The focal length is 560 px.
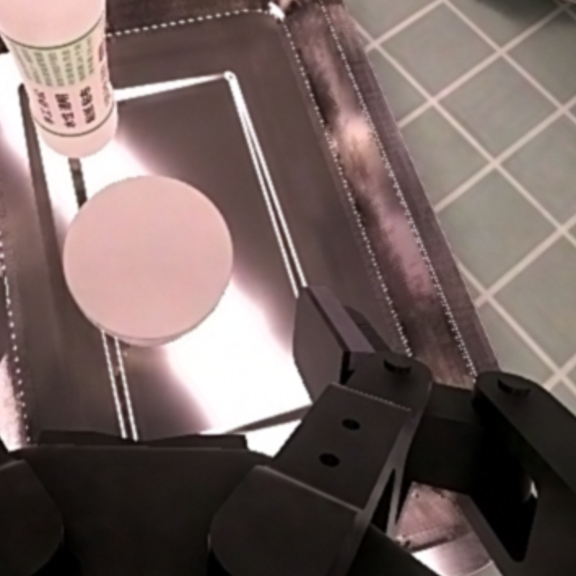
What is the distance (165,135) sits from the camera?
228mm

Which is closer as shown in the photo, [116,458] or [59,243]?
[116,458]

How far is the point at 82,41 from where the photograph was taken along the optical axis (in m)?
0.146

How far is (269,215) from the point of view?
23.1 centimetres

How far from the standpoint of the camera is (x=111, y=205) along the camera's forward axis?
0.552 ft

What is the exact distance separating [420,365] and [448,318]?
112mm

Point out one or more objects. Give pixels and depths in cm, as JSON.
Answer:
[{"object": "white bottle", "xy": [51, 44], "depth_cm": 14.0}]

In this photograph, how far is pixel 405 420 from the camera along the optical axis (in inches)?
3.49

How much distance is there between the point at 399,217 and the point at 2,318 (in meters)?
0.153

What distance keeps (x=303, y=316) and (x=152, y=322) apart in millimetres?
47

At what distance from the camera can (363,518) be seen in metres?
0.071

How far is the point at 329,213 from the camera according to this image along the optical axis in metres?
0.237

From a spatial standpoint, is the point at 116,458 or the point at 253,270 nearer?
the point at 116,458

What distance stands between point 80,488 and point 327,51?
0.217m

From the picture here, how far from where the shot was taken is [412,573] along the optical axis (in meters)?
0.071

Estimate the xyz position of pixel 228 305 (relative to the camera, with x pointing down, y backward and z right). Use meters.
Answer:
(0.005, -0.219, -0.025)

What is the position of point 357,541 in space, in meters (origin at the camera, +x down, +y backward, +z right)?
(0.027, -0.070, 0.007)
